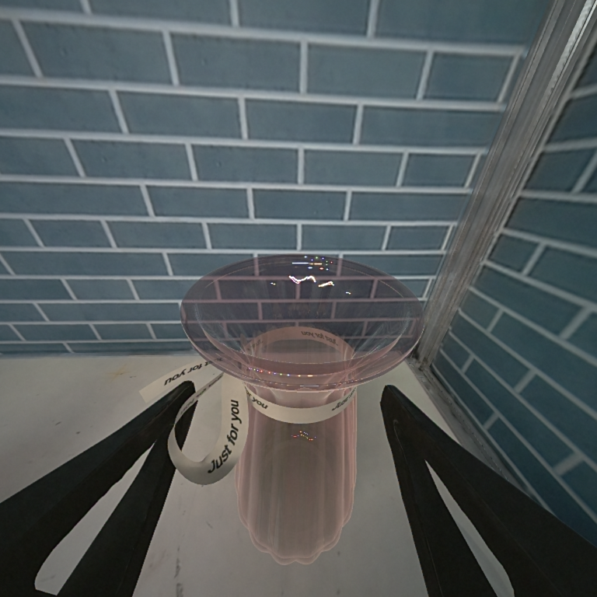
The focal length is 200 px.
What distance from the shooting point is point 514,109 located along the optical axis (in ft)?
0.71

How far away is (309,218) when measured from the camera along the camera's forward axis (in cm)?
26.8

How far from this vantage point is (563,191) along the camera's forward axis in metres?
0.20

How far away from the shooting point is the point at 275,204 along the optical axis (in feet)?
0.84

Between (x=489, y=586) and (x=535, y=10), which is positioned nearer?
(x=489, y=586)

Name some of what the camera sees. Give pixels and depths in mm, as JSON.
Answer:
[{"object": "reddish glass vase", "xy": [290, 366], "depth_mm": 50}]

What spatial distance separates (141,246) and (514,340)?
0.49 m

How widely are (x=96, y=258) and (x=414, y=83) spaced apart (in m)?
0.44

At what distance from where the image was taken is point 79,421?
0.24 m

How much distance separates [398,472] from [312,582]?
15.4cm

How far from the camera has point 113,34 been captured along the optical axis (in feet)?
0.59

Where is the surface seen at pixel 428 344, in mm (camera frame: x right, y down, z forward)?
(232, 83, 357)

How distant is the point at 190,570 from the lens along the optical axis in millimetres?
151

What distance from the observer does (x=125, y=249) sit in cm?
27.5

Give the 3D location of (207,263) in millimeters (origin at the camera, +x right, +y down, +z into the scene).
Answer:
(-132, -51, 291)

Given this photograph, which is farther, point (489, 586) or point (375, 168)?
point (375, 168)

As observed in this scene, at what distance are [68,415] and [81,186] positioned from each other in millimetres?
279

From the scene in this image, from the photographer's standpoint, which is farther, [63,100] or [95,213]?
[95,213]
